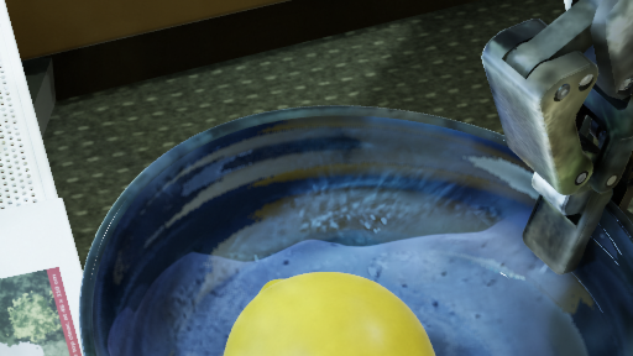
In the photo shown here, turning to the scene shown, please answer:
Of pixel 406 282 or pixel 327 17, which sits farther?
pixel 327 17

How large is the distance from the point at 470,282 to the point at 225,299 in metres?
0.086

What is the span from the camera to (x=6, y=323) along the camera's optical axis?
88.6cm

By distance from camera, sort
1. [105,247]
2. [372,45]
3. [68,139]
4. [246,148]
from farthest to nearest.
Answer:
[372,45] → [68,139] → [246,148] → [105,247]

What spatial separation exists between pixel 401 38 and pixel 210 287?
4.587 feet

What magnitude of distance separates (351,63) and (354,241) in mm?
1337

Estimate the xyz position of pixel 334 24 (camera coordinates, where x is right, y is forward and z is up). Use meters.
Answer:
(0.020, 1.978, 0.173)

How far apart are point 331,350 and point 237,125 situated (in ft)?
0.346

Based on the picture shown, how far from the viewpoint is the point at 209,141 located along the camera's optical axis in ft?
1.977

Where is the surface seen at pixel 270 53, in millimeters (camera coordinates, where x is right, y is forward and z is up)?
(-52, 1963, 138)

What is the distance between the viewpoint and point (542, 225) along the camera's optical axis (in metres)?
0.596

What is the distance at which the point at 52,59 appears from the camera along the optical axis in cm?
185.6

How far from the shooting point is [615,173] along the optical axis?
1.855 ft

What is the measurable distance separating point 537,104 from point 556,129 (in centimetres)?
1.7

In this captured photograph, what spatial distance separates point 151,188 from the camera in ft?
1.938

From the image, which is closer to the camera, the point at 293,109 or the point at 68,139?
the point at 293,109

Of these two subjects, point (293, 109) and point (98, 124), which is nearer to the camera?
point (293, 109)

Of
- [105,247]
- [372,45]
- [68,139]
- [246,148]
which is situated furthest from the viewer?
[372,45]

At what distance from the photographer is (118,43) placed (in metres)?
1.876

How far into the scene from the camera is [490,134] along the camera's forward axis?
1.982 feet

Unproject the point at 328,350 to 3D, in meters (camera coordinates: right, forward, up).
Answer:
(0.004, 0.535, -0.052)

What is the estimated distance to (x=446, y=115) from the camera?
189.7cm

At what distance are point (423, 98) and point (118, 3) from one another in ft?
1.151
